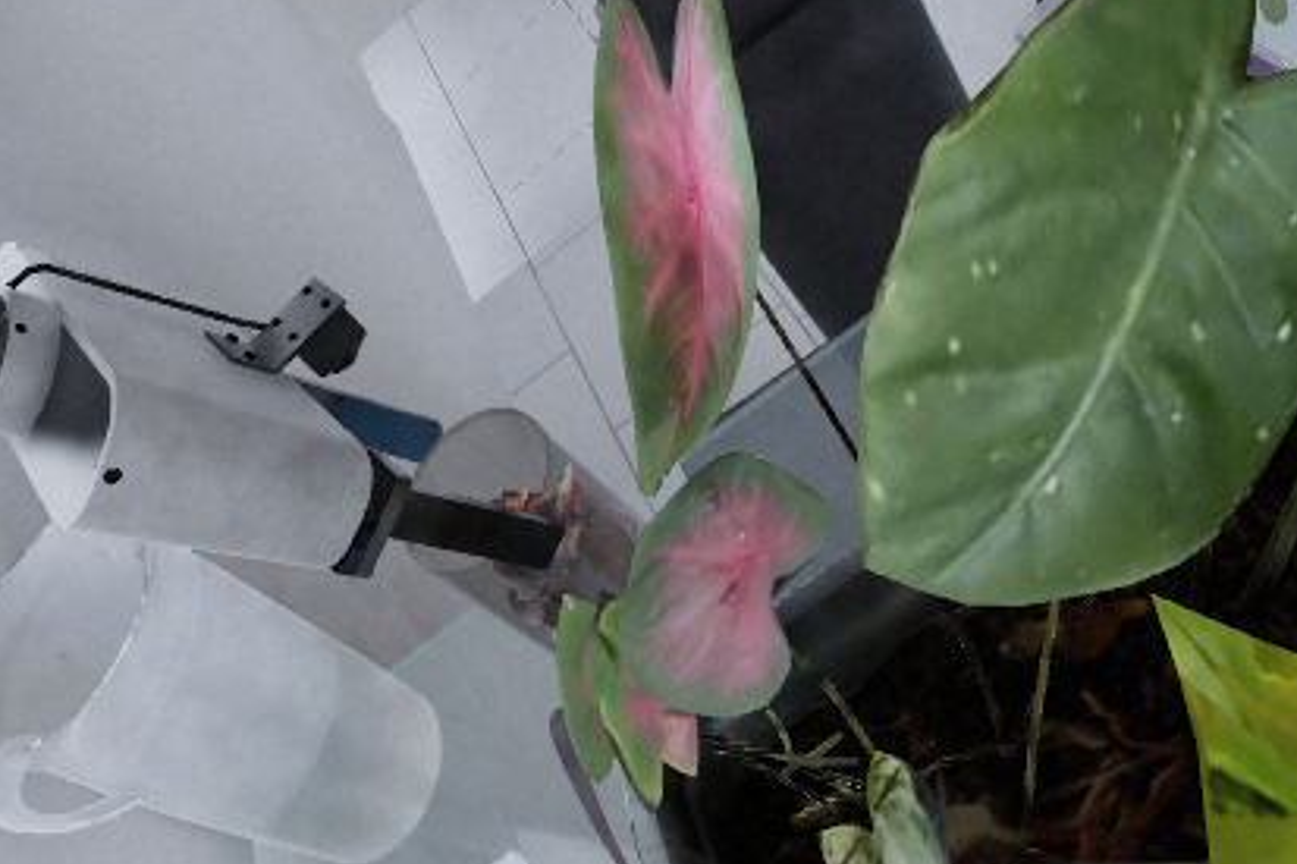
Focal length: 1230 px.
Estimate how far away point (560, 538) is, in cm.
47.9
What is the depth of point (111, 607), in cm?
64.8
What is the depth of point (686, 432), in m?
0.339
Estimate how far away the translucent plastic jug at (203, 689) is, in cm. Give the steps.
Physical size ≈ 12.0 cm
Edge pixels: (176, 816), (229, 571)
Size in pixels = √((229 − 176)² + (816 − 571)²) = 251 px
Depth = focal length × physical size / size in pixels = 1230 × 12.0 / 251 = 58.8 cm
